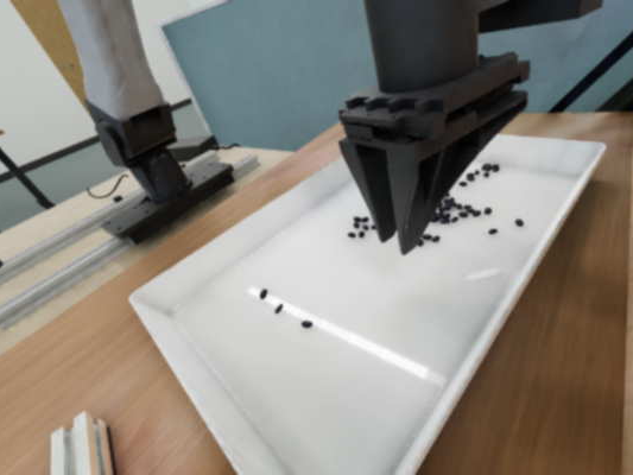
> What's the as-the-crow-flies distance from the white tray located at column 267, row 387 to the spot at column 514, row 209?
About 26.4 centimeters.
> From this vantage point, how far off is the white tray located at column 267, row 387?
It's roughly 20.9 centimeters from the lens.
> I need the actual distance from the spot at column 211, row 386 to the spot at column 409, row 344, not the on-screen one.
Roughly 13.4 centimeters in a straight line.
> Which is the closer of the two, the spot at column 409, row 344 or the spot at column 514, row 209?
That's the spot at column 409, row 344.
